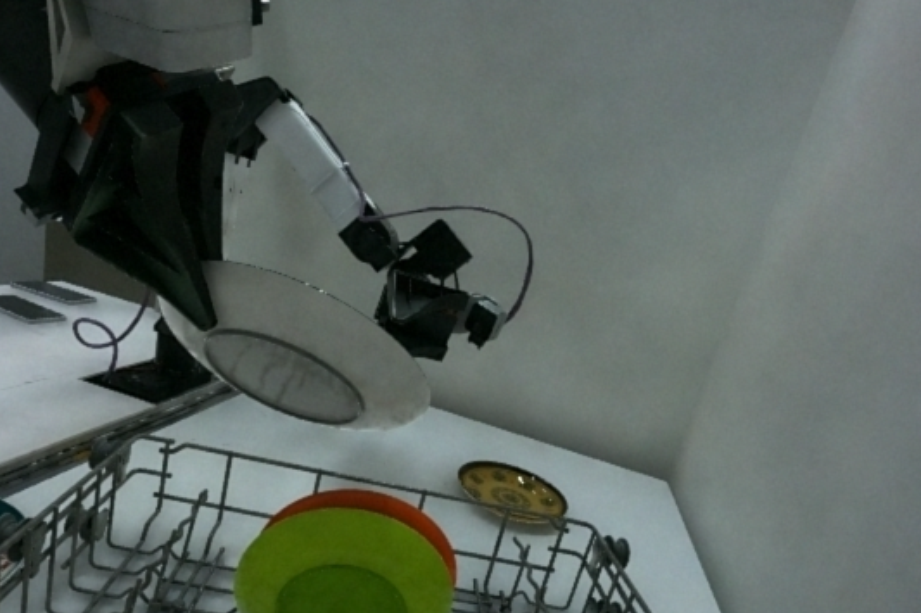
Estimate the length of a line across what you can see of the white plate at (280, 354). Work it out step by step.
Actual size ≈ 13.9 cm
Opposite edges: (214, 308), (425, 413)
Apparent size = √((425 - 214)² + (413 - 308)²) = 236 px
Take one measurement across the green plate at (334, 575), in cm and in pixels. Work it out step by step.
Actual size ≈ 14.9 cm
Opposite edges: (233, 582), (452, 597)
Apparent size = √((452 - 233)² + (597 - 582)²) = 220 px
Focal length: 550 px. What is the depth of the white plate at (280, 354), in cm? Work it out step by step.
Depth = focal length × actual size / apparent size = 550 × 13.9 / 236 = 32.4 cm
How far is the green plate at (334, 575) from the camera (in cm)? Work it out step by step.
Depth = focal length × actual size / apparent size = 550 × 14.9 / 220 = 37.2 cm
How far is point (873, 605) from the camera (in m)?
0.405
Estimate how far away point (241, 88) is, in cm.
70.3
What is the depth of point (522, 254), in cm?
97.2
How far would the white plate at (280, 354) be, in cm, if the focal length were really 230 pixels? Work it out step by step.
Depth = focal length × actual size / apparent size = 230 × 13.9 / 236 = 13.5 cm
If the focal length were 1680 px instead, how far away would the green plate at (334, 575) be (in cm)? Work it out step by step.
Depth = focal length × actual size / apparent size = 1680 × 14.9 / 220 = 113.8 cm
